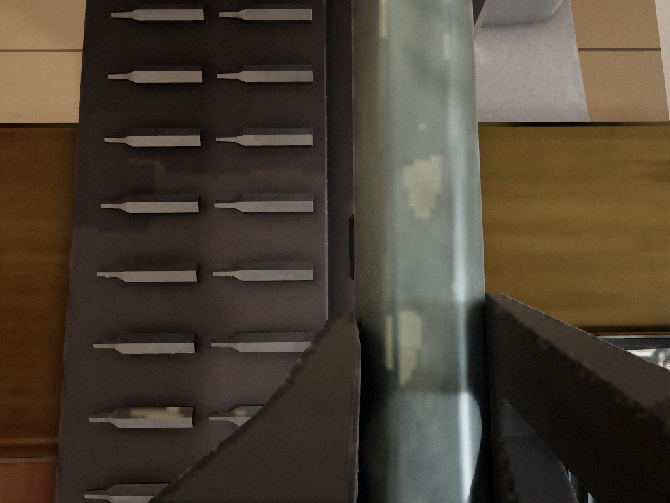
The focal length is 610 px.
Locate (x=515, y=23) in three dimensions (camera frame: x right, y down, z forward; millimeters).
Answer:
(205, -259, 695)

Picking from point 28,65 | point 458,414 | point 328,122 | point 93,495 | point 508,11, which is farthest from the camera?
point 28,65

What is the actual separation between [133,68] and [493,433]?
102 mm

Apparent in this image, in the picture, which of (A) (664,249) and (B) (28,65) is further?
(B) (28,65)

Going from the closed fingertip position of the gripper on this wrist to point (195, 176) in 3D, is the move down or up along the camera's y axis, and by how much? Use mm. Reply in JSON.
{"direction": "up", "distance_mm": 28}

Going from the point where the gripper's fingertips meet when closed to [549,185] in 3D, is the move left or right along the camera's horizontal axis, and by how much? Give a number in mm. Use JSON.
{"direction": "right", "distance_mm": 41}

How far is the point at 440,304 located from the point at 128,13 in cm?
10.0

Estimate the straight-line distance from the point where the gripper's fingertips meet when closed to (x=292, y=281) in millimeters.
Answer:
45

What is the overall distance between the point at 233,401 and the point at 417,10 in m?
0.079

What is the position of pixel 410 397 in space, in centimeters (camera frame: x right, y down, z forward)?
(0.9, 1.7, 7.0)

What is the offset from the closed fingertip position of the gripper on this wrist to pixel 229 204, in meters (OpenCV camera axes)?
(-0.032, -0.022, 0.041)

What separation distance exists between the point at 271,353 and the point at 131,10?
7.9 centimetres

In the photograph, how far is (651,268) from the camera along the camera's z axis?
0.145 meters

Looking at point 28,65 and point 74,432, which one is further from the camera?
point 28,65

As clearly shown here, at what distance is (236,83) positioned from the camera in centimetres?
13.0

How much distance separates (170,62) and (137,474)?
0.276 feet

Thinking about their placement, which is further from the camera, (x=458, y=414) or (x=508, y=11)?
(x=508, y=11)

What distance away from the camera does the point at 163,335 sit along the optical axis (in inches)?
4.70

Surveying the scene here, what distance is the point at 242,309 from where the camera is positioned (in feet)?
0.400

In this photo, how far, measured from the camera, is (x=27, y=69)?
0.941m

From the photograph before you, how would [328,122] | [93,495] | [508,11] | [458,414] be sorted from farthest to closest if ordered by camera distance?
[508,11] → [328,122] → [93,495] → [458,414]

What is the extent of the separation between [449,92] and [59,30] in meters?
1.034

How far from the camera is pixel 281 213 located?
12.5 centimetres

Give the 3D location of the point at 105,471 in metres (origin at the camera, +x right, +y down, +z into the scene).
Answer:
(-0.044, 0.042, 0.117)

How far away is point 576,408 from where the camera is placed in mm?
49

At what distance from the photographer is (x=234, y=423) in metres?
0.117

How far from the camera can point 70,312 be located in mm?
122
